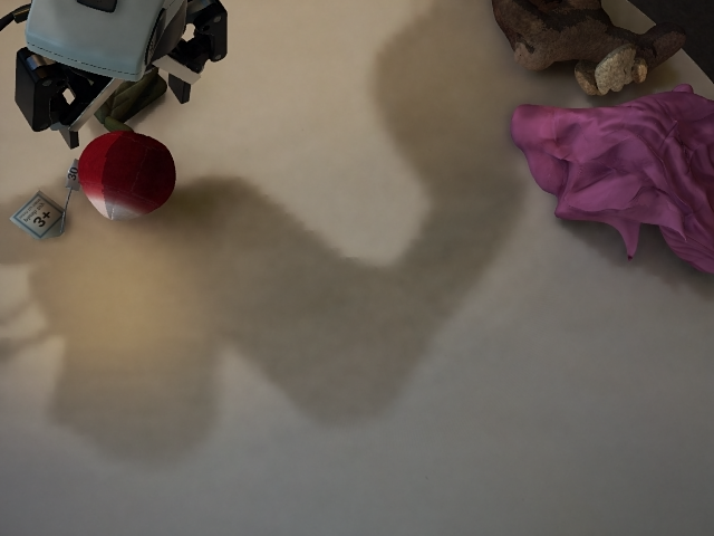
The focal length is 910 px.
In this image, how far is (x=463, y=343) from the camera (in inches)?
31.81

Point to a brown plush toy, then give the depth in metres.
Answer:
(592,41), 0.927 metres

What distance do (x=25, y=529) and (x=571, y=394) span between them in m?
0.463

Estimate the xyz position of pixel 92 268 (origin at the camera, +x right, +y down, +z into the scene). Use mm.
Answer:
(-220, 0, 758)

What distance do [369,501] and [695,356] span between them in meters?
0.348

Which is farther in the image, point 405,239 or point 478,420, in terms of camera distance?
point 405,239

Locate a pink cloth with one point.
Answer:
(602, 159)

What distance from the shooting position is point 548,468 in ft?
2.556

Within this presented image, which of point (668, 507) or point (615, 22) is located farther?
point (615, 22)

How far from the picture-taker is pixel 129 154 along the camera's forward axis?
727 mm

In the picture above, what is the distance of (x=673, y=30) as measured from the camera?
0.936 metres

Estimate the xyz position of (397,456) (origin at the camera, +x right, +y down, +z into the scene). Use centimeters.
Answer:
(3.4, 15.5, 75.3)

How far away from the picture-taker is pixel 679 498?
31.33 inches

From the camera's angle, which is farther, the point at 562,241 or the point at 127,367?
the point at 562,241

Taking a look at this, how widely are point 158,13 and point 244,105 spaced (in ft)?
1.168

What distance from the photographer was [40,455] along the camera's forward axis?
0.690 m

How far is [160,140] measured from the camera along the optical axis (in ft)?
2.691

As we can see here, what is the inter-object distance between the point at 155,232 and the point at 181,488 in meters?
0.218

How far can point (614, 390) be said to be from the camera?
32.42 inches
